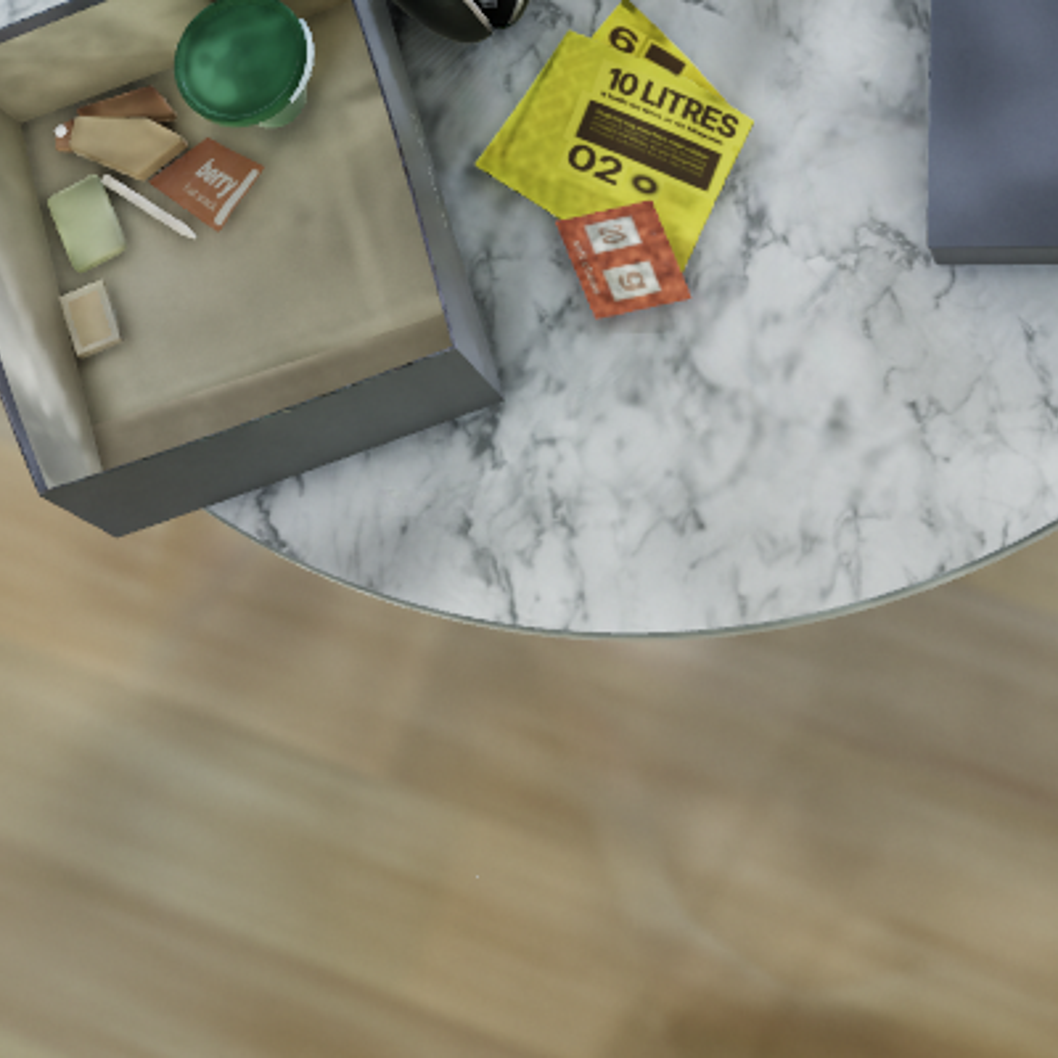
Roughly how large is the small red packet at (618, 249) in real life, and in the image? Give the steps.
Actual span ≈ 7.0 cm
Edges: (604, 212), (643, 309)
Apparent span = √((643 - 604)² + (309 - 212)²) = 105 px
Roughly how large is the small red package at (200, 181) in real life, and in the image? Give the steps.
Actual span ≈ 4.9 cm
Edges: (182, 208), (225, 148)
Apparent span = √((225 - 182)² + (208 - 148)²) = 74 px
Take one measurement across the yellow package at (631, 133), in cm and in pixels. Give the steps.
Actual span ≈ 12.8 cm
Edges: (580, 216), (682, 53)
Apparent span = √((682 - 580)² + (216 - 53)²) = 192 px
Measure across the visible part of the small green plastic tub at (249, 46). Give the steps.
Actual span ≈ 9.1 cm
Edges: (174, 63), (311, 63)
Apparent span = 311 - 174 = 137 px
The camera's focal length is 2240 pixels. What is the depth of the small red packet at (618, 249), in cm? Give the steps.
Distance = focal length · actual span / apparent span = 2240 · 7.0 / 105 = 149.3 cm
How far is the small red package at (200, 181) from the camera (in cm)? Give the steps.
Distance = focal length · actual span / apparent span = 2240 · 4.9 / 74 = 148.3 cm
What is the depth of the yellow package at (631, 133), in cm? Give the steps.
Distance = focal length · actual span / apparent span = 2240 · 12.8 / 192 = 149.3 cm
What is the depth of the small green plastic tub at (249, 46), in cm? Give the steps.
Distance = focal length · actual span / apparent span = 2240 · 9.1 / 137 = 148.8 cm
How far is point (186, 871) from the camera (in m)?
2.138
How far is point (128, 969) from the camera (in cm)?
212.5
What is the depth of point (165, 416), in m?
1.456
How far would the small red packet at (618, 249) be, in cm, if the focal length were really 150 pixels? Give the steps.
Distance = focal length · actual span / apparent span = 150 · 7.0 / 105 = 10.0 cm
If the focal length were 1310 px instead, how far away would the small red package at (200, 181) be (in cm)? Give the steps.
Distance = focal length · actual span / apparent span = 1310 · 4.9 / 74 = 86.7 cm
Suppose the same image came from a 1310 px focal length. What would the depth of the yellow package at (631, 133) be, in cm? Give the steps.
Distance = focal length · actual span / apparent span = 1310 · 12.8 / 192 = 87.3 cm
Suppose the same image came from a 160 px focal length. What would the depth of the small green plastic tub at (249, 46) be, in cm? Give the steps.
Distance = focal length · actual span / apparent span = 160 · 9.1 / 137 = 10.6 cm
